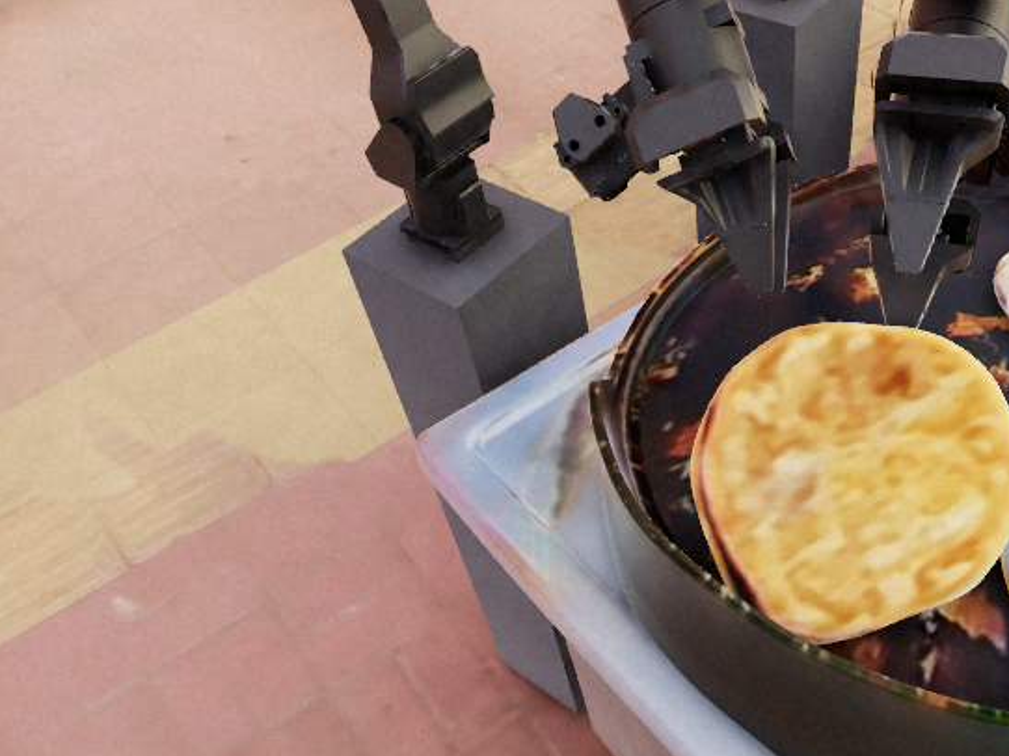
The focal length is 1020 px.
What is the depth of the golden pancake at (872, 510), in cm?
56.6
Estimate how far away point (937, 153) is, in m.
0.490
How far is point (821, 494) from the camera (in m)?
0.567
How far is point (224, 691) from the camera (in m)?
1.451
